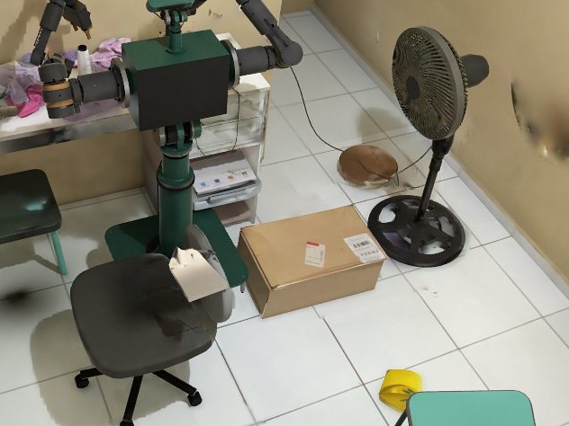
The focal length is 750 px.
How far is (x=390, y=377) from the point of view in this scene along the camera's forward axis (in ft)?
10.09

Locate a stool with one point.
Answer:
(8, 204)

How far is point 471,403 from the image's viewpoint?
8.303 feet

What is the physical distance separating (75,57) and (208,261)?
3.793ft

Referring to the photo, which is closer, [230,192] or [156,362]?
[156,362]

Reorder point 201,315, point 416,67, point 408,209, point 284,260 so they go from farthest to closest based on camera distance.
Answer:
point 408,209
point 284,260
point 416,67
point 201,315

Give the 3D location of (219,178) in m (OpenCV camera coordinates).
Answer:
(-0.294, -0.156, 3.391)

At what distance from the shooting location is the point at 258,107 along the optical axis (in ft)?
10.47

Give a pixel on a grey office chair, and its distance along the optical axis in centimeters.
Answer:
(166, 315), 270.1 centimeters

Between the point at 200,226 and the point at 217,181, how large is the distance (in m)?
0.23

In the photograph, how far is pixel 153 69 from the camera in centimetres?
238.7

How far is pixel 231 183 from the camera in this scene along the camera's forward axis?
3.37 meters

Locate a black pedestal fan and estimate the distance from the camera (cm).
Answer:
(436,106), 295.9 cm

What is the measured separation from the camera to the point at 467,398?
254.5 cm

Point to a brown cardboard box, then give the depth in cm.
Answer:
[328,261], 328.6 cm

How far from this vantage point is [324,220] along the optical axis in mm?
3455

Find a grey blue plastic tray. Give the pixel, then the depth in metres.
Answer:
(224, 199), 3.340 metres

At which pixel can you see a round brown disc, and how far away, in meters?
(374, 170), 3.948 meters

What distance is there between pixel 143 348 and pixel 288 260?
87.7 cm

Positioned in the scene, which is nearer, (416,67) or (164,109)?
(164,109)

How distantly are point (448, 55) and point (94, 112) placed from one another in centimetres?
135.9

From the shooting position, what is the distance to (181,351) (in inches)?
102.27

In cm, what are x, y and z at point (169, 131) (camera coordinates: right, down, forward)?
(-40.2, -28.5, 263.7)
